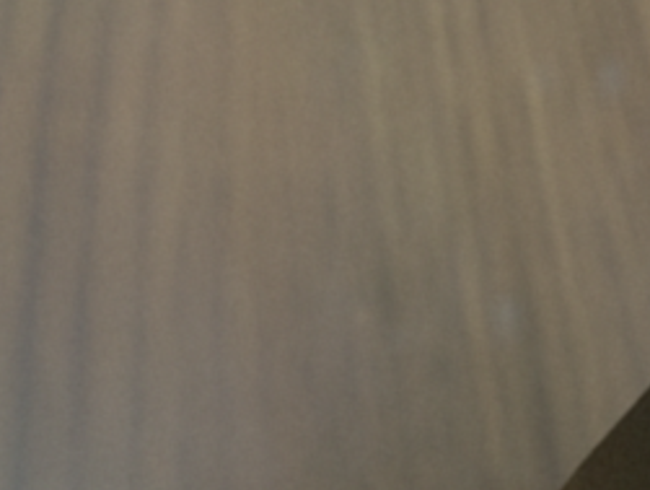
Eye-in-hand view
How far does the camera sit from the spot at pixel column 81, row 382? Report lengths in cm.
17.5 centimeters
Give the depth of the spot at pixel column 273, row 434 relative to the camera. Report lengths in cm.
17.6 centimeters
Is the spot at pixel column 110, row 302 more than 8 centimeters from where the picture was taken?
yep
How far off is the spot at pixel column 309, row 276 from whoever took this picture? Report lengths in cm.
18.9 centimeters
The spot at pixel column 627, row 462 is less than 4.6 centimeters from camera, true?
nope
